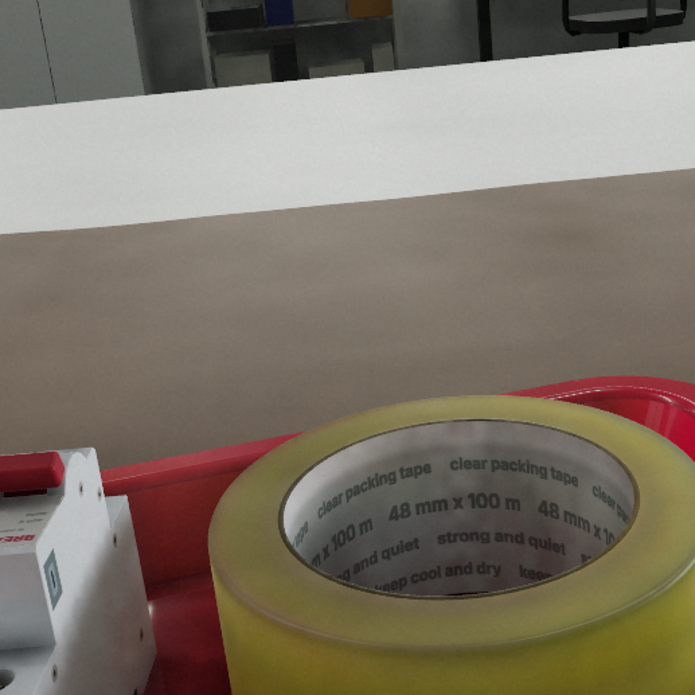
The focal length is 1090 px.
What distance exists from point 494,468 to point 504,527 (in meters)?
0.017

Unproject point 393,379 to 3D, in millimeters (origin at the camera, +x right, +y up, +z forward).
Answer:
(19, -13, 452)

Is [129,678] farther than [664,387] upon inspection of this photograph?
No

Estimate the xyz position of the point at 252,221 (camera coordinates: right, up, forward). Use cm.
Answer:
(-6.3, 8.4, 72.8)

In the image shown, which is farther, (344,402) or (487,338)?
(487,338)

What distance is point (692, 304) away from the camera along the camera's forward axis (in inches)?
19.54

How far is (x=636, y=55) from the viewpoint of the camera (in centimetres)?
138.3

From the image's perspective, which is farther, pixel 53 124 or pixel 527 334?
pixel 53 124

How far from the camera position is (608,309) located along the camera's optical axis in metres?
0.502

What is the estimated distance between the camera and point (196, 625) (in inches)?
11.79

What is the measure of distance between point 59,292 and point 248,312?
131 millimetres

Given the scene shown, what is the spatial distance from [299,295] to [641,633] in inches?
15.25

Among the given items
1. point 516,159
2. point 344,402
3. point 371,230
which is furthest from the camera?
point 516,159

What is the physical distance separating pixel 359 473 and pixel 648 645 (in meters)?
0.094

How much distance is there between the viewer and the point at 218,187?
0.863 m

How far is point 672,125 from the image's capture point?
0.917m

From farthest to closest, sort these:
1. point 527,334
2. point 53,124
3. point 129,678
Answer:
1. point 53,124
2. point 527,334
3. point 129,678

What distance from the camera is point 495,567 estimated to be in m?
0.294

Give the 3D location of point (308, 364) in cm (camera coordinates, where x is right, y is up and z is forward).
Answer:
(-1.7, -0.8, 47.8)

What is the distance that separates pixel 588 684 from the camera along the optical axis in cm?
19.9

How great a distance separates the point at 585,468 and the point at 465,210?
1.478 ft

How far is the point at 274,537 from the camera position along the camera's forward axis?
0.237 metres

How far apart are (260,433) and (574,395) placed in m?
0.133
